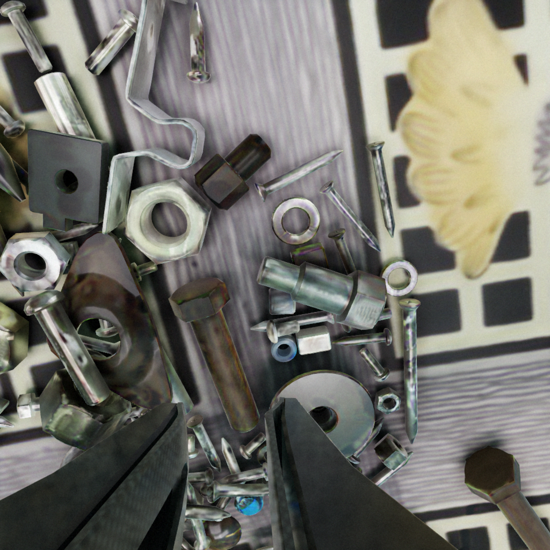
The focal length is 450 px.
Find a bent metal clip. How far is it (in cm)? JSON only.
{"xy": [123, 173], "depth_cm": 10.8}
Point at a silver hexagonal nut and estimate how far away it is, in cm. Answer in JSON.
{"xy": [12, 265], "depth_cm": 11.1}
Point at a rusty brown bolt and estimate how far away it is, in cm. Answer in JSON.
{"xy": [201, 309], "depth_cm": 11.4}
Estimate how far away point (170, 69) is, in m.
0.11
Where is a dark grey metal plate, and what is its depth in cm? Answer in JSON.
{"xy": [52, 203], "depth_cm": 10.9}
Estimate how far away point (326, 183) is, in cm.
11.9
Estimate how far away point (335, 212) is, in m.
0.12
